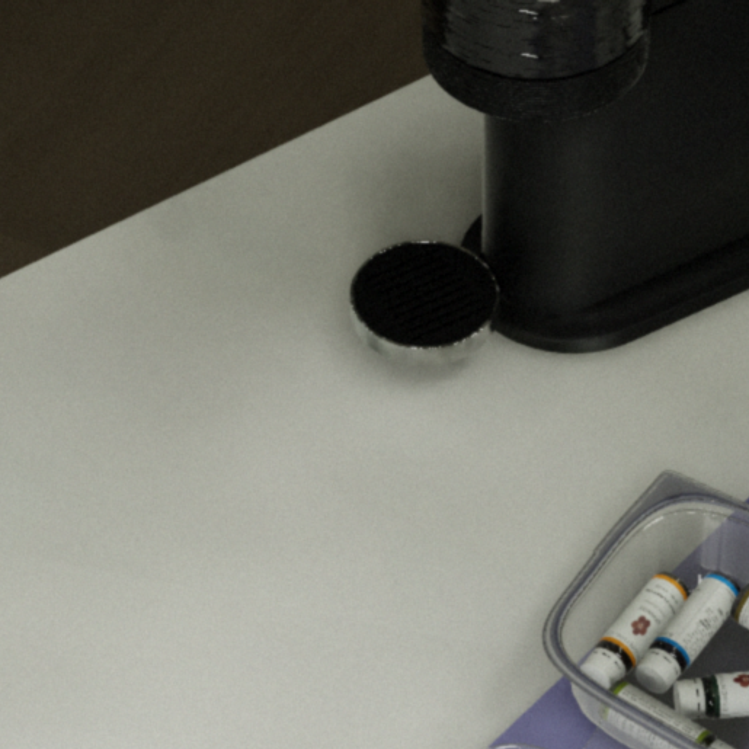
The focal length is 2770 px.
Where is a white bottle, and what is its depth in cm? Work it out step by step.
Pixel: (684, 624)
Edge pixels: (681, 606), (715, 633)
Apparent size = √((715 - 681)² + (633 - 606)²) = 43 px
Physical size ≈ 2.4 cm
Depth = focal length · physical size / apparent size = 2770 · 2.4 / 43 = 154.6 cm
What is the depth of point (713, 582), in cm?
153.4
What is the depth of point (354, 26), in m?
2.99
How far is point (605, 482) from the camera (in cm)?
161.8
